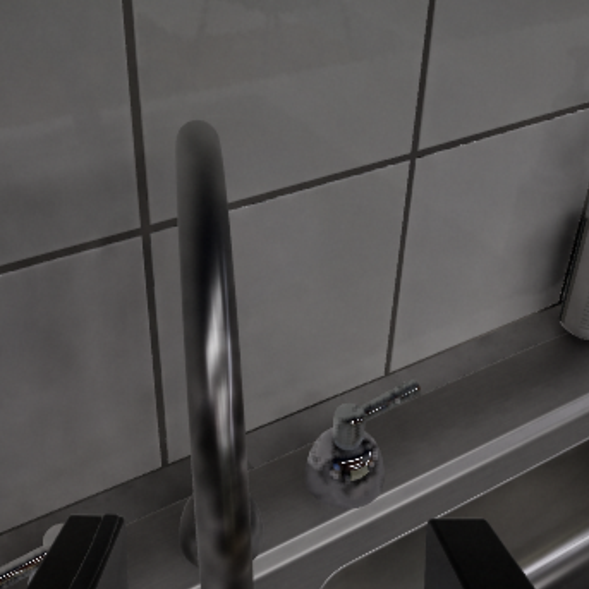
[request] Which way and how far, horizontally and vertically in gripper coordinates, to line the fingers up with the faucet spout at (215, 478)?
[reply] Go 1.5 centimetres to the left and 3.2 centimetres down.
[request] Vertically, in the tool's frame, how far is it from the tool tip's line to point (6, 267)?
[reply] A correction of 0.9 centimetres up.
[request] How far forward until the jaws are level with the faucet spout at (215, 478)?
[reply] Roughly 13.4 centimetres ahead of the tips.
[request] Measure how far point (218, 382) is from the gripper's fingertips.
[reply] The gap is 13.9 centimetres.
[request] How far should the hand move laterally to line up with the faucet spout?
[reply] 1.5 centimetres to the left.
